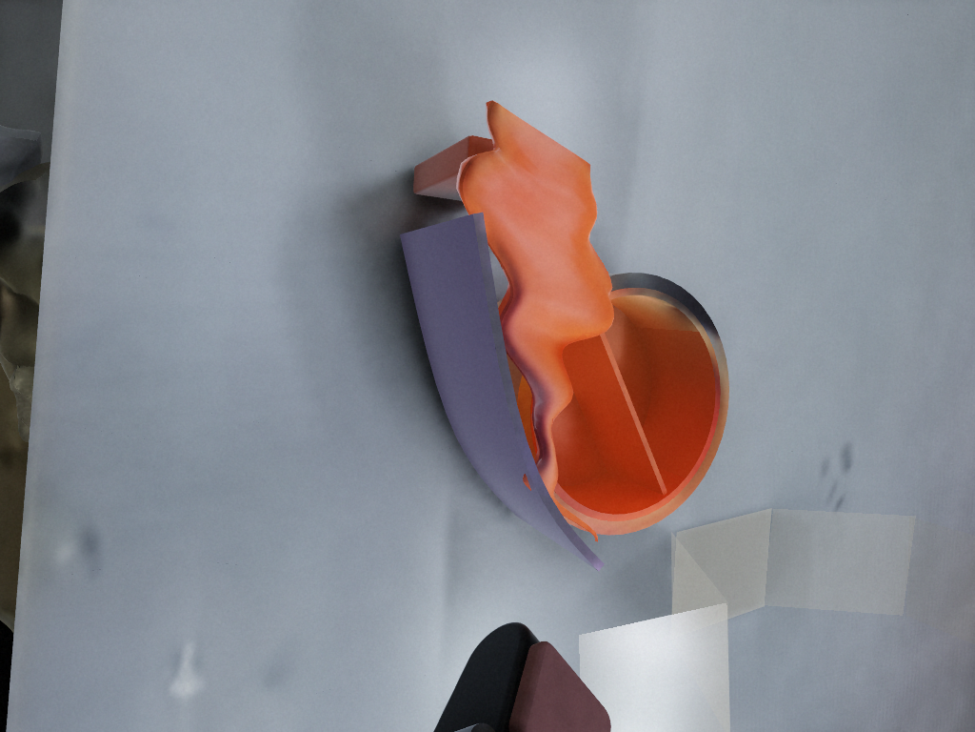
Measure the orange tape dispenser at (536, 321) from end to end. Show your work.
Physical size ≈ 15.2 cm
Edge pixels: (414, 167), (681, 505)
Size in the image = √((681 - 414)² + (505 - 167)²) = 431 px
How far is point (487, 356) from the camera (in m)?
0.18
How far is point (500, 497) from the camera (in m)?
0.24
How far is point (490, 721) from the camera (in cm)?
10.0
